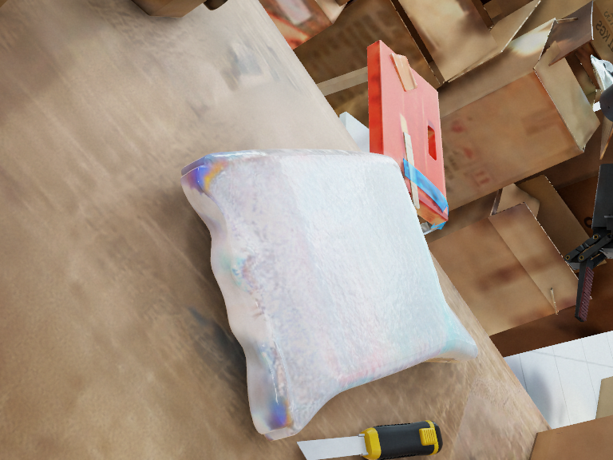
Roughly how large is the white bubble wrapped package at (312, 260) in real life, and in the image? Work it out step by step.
Actual size ≈ 23.4 cm
Edges: (265, 149), (364, 383)
Apparent size = √((364 − 265)² + (383 − 149)²) = 254 px
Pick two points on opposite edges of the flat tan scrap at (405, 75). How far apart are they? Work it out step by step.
Actual size ≈ 8.3 cm
Edges: (396, 54), (411, 89)
Apparent size = √((411 − 396)² + (89 − 54)²) = 38 px
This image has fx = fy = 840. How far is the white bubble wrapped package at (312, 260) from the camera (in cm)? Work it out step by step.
Depth = focal length × actual size ÷ apparent size = 840 × 23.4 ÷ 254 = 77.4 cm
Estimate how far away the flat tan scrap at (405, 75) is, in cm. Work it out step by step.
Depth = focal length × actual size ÷ apparent size = 840 × 8.3 ÷ 38 = 183.5 cm
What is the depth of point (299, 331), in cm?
73.6
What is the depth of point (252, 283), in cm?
72.5
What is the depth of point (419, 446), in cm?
89.8
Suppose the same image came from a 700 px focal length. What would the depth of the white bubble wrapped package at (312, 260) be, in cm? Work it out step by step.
Depth = focal length × actual size ÷ apparent size = 700 × 23.4 ÷ 254 = 64.5 cm
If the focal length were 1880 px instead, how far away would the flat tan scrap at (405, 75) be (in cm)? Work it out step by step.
Depth = focal length × actual size ÷ apparent size = 1880 × 8.3 ÷ 38 = 410.6 cm
